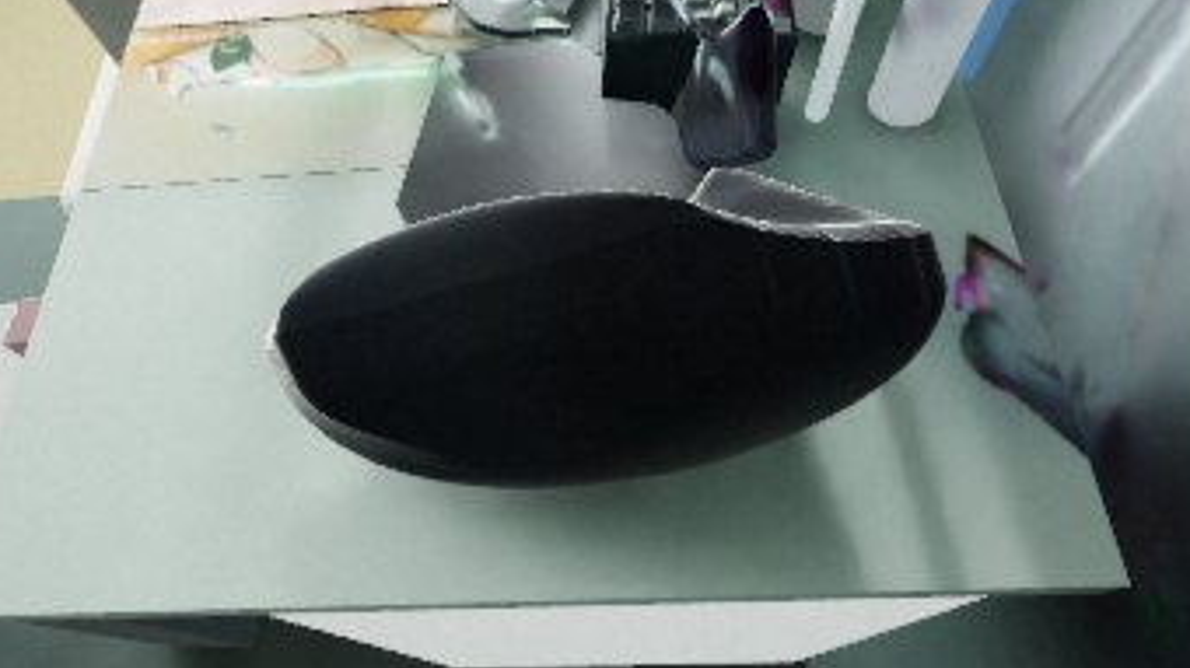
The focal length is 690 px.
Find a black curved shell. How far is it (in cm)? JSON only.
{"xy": [509, 292], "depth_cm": 27.9}
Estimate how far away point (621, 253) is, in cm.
26.0
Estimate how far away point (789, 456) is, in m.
0.425
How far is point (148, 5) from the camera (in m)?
0.653
